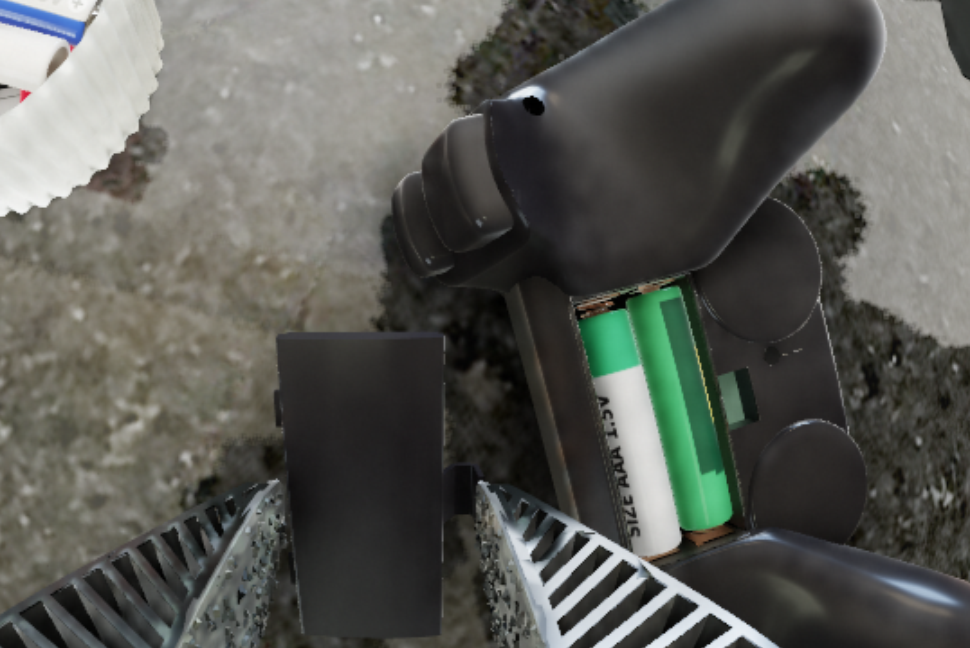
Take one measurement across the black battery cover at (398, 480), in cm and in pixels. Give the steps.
Actual size ≈ 2.7 cm
Opposite edges: (286, 491), (482, 473)
Size in pixels = √((482 - 286)² + (491 - 473)²) = 197 px
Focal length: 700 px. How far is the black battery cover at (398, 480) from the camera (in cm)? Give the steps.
Depth = focal length × actual size / size in pixels = 700 × 2.7 / 197 = 9.6 cm
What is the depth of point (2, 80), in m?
0.098
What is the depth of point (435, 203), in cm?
11.1
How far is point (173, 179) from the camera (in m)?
0.136
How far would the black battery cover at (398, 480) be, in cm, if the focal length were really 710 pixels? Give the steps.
Depth = focal length × actual size / size in pixels = 710 × 2.7 / 197 = 9.7 cm
